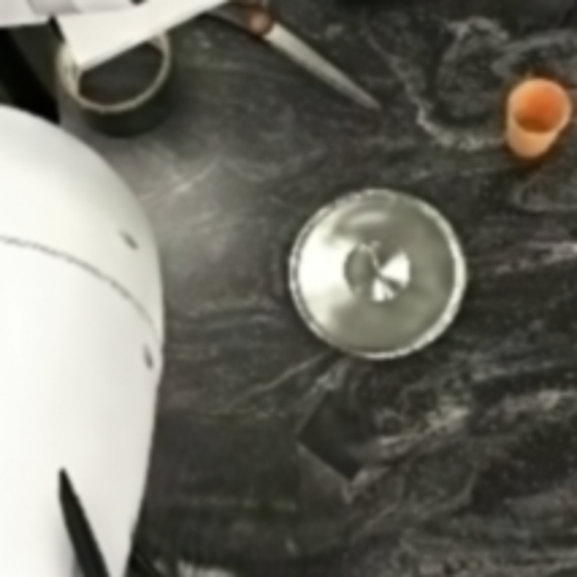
<question>How far away does the orange cup at (537, 98) sit from the point where this was shot? Measure in meters.</question>
<answer>Close to 0.827 metres.</answer>
<question>How far off is the tape at (142, 115) from whoever took this picture? Measure in meters.</question>
<answer>Approximately 0.843 metres.</answer>
<question>Which is nearer to the camera, would you say: the silver metal pot lid at (404, 280) or pixel (47, 445)?</question>
<answer>I'd say pixel (47, 445).</answer>
<question>Find the distance between the scissors at (245, 6) and the camera. Measure in meters.</question>
<answer>Estimated at 0.887 metres.</answer>
<question>Depth order question: does pixel (115, 185) come after pixel (302, 212) going away from the camera?</question>
<answer>No</answer>
<question>I'd like to know the distance between pixel (372, 559) and the silver metal pot lid at (404, 280). Measure in meters.</question>
<answer>Somewhere around 0.190 metres.</answer>
<question>Where along the depth axis is pixel (144, 52), counting from the camera? Measure in meters.</question>
<answer>Roughly 0.891 metres from the viewpoint.</answer>
